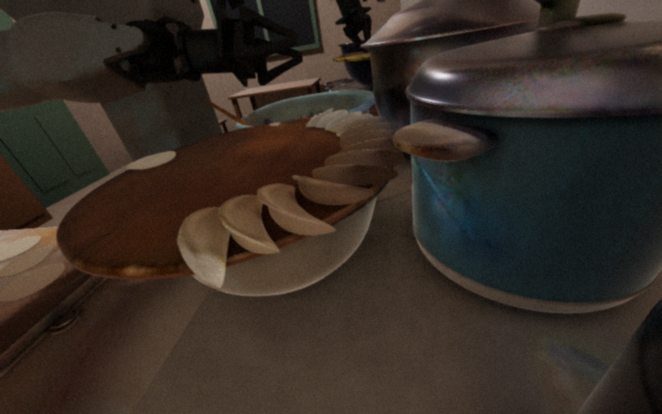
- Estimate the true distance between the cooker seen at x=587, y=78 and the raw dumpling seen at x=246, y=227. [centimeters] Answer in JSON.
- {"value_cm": 22.3}
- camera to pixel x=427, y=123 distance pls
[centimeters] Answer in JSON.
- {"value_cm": 21.6}
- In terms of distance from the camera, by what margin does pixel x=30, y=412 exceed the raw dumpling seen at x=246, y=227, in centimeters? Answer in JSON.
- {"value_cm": 6.2}
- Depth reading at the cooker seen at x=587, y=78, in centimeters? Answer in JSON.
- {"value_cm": 15.0}
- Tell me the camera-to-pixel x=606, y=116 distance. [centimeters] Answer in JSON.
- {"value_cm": 15.2}
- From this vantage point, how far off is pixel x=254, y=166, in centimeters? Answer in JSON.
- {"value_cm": 33.4}
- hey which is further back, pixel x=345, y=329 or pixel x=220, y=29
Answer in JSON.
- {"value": "pixel x=220, y=29"}
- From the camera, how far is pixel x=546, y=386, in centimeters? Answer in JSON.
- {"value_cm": 20.8}
